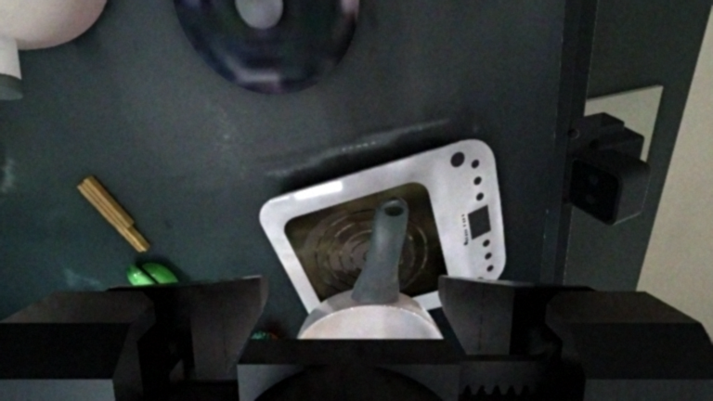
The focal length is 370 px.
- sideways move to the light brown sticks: left by 190 mm
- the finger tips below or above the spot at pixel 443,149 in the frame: below
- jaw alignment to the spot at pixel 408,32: right by 36 mm; up by 139 mm
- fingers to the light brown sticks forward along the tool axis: 106 mm
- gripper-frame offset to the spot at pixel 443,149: right by 61 mm; up by 63 mm; forward by 78 mm
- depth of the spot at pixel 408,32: 243 mm
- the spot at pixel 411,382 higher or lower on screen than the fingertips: lower
